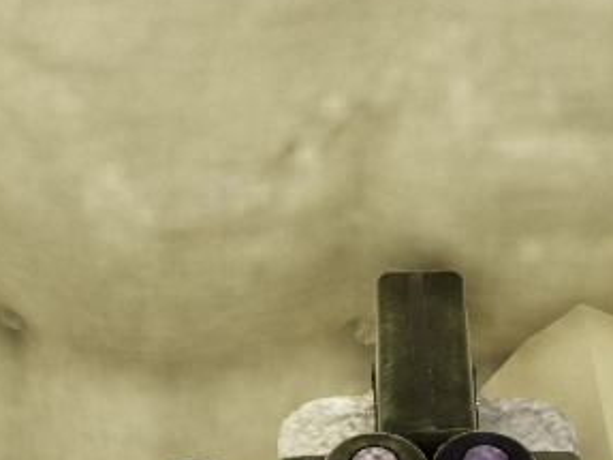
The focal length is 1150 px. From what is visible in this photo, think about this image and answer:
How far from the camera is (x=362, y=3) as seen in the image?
0.515 feet

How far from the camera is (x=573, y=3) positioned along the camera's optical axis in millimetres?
148

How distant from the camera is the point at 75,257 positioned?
0.166 meters

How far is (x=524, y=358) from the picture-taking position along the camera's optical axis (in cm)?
17.3

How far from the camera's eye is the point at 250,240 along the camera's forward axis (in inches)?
6.38

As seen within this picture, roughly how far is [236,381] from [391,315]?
0.041 metres

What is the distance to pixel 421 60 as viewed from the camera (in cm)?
15.3

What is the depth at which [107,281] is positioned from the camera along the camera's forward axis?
0.166m

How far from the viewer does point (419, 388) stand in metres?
0.142

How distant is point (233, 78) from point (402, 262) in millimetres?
38

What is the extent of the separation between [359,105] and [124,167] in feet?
0.107

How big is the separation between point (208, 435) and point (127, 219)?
0.154ft

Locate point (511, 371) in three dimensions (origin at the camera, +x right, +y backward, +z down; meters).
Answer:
(0.031, -0.175, 0.022)

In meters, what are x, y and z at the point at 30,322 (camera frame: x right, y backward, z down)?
(-0.045, -0.193, 0.015)

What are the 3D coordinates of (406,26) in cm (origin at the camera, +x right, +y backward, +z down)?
(1.4, -15.4, -2.7)

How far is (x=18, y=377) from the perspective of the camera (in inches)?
7.90
